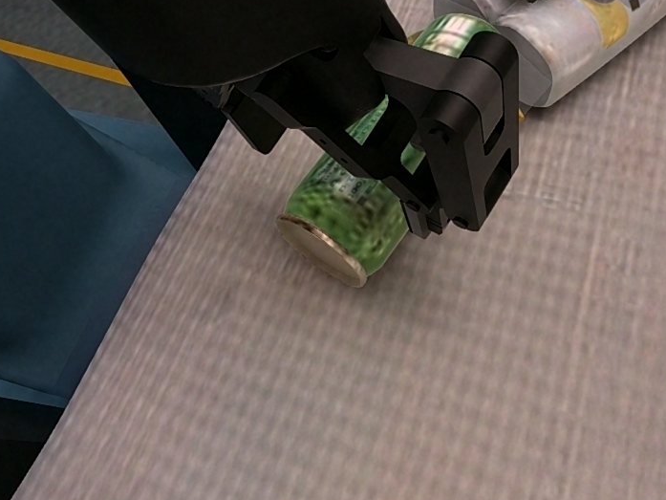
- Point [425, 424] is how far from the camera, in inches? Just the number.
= 8.7
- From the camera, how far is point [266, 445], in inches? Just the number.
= 9.0
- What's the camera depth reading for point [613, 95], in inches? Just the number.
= 10.8
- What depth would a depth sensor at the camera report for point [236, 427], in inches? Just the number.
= 9.2
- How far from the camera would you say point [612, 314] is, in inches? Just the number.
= 8.9
